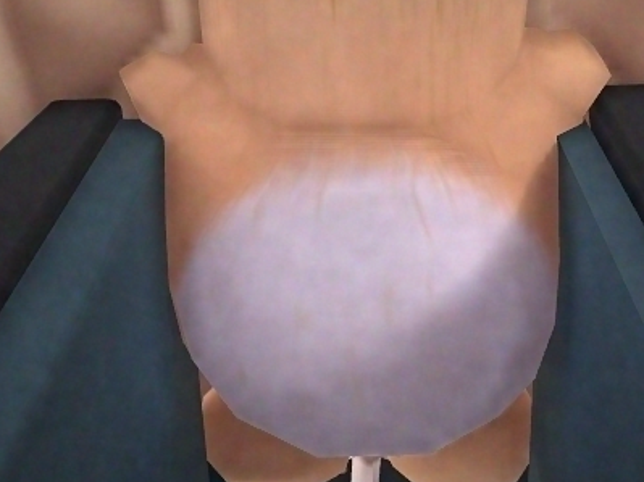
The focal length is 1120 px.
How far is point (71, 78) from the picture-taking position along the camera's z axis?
6.4 cm

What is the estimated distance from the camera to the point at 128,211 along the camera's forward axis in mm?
52

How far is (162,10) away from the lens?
0.199 feet

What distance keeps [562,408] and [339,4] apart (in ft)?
0.082

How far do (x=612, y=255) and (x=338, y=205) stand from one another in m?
0.014

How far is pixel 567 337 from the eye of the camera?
0.058 m

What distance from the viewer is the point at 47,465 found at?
39 mm

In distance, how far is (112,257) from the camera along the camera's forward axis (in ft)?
0.160

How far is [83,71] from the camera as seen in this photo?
2.49 inches

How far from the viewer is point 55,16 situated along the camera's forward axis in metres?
0.061

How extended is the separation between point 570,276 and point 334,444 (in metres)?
0.015

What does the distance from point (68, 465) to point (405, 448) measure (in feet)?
0.074

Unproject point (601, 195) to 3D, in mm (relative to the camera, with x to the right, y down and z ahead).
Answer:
(13, -2, 52)

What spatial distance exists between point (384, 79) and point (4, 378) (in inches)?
0.96

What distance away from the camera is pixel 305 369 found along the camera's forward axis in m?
0.055

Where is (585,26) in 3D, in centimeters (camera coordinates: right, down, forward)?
(1.5, -1.2, 6.2)

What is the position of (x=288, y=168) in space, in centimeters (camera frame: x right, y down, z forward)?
(-0.2, -0.4, 5.5)

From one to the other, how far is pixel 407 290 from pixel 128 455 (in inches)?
0.59
